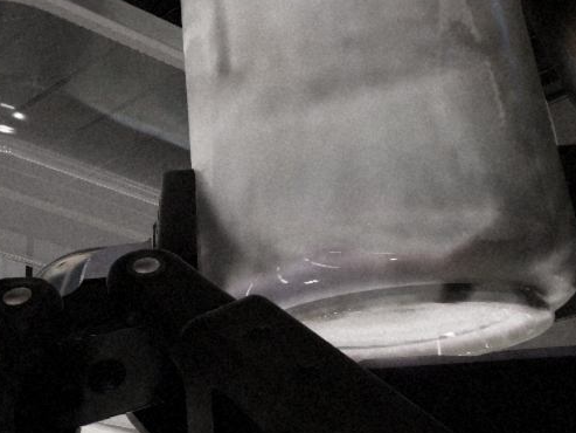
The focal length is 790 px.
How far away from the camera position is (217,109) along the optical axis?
146 mm

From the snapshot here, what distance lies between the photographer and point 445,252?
0.405 ft

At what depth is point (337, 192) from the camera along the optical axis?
0.414ft

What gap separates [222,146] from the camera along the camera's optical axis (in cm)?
14.3

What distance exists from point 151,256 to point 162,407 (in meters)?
0.024

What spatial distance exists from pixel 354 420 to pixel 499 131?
0.069 m

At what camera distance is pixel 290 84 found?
0.135m

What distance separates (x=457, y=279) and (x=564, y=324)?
27.4 centimetres

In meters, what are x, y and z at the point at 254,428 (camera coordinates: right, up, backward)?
(-0.005, -0.027, -0.104)

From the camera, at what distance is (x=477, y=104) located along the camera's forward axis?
13.3cm

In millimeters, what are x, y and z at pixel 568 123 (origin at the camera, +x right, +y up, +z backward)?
(137, 46, -394)

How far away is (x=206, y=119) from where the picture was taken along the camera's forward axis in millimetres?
149

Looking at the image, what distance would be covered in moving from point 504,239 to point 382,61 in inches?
1.37

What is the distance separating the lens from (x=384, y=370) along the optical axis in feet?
0.327

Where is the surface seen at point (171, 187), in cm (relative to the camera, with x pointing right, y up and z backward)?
(-2.2, 0.5, -14.9)

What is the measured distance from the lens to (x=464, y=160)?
0.128 m

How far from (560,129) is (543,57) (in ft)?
0.260
